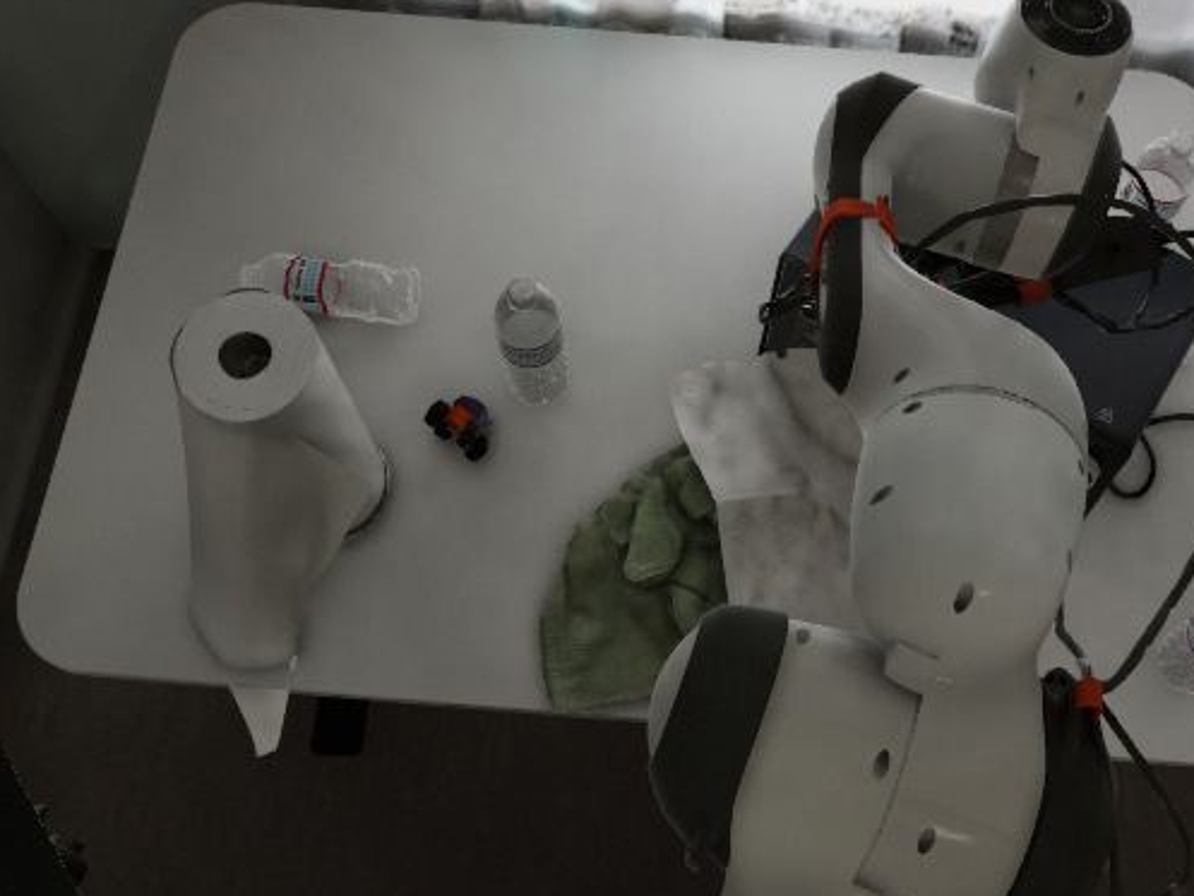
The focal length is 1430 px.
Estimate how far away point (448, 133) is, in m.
1.602
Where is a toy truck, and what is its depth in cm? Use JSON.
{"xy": [474, 411], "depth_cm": 139.8}
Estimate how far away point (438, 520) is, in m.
1.407
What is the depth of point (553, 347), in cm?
135.5
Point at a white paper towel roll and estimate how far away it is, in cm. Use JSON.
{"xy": [282, 423], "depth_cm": 116.2}
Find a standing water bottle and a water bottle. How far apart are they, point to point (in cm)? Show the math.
Standing water bottle: pixel (527, 332), depth ≈ 131.4 cm
Water bottle: pixel (392, 291), depth ≈ 145.0 cm
Difference across the image ≈ 16.1 cm
Depth difference = 145.0 - 131.4 = 13.6 cm
Distance = √(difference across the image² + depth difference²) = √(16.1² + 13.6²) = 21.1 cm
